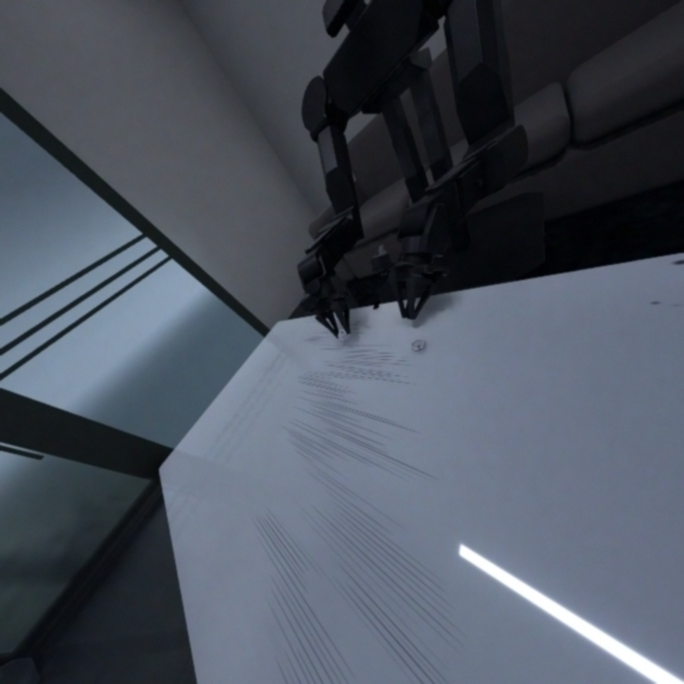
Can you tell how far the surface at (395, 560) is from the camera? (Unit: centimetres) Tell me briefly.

Close to 22.4 cm.

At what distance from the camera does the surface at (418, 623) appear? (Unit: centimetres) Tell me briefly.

Roughly 18.8 cm from the viewpoint.

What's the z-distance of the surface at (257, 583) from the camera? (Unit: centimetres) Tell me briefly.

About 28.8 cm from the camera.

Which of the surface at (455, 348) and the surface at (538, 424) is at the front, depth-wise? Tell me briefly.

The surface at (538, 424), it seems.

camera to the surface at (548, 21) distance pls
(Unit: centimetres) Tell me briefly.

I'd estimate 98.3 cm.

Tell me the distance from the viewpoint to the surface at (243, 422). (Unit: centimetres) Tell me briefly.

58.5 cm from the camera.

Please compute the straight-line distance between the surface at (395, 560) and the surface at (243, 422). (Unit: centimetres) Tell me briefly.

Somewhere around 49.8 cm.

